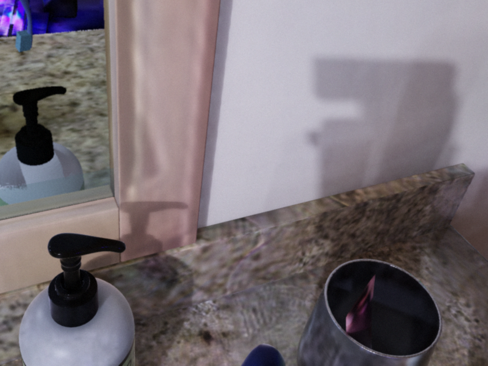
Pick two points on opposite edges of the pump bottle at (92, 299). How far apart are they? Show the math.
True size ≈ 5.4 cm
Endpoints: (33, 299), (126, 299)
Apparent size = 126 - 33 = 93 px
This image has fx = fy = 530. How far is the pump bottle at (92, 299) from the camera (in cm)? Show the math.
Distance = focal length · true size / apparent size = 530 · 5.4 / 93 = 30.8 cm
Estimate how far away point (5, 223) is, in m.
0.34
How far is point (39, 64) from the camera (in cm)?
29.0
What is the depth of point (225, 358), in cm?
42.9
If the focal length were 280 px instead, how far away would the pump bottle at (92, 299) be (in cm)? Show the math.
Distance = focal length · true size / apparent size = 280 · 5.4 / 93 = 16.3 cm
